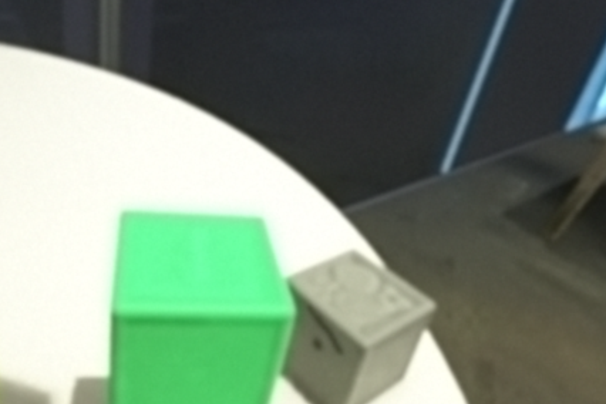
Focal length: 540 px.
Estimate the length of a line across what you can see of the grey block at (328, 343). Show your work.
Actual size ~ 7.3 cm
Edges: (291, 381), (396, 276)
Apparent size = sqrt((396 - 291)**2 + (381 - 276)**2) = 148 px
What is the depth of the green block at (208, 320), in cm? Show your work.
Actual size ~ 5.2 cm
Edges: (109, 318), (292, 322)
Apparent size = sqrt((292 - 109)**2 + (322 - 318)**2) = 183 px
Depth = focal length * actual size / apparent size = 540 * 5.2 / 183 = 15.3 cm
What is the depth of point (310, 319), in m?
0.25
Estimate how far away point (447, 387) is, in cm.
28.0
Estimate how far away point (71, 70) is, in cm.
60.7
